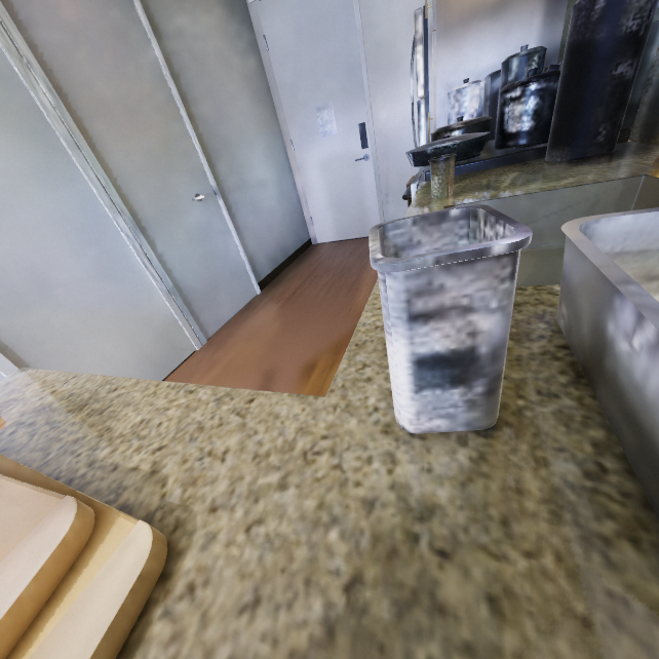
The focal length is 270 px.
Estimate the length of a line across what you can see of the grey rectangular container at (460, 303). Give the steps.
Physical span ≈ 14.9 cm
Edge pixels: (445, 209), (480, 429)
Span in pixels = √((480 − 445)² + (429 − 209)²) = 223 px
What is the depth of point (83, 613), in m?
0.142
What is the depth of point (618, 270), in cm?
16.3
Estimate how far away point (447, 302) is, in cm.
13.8
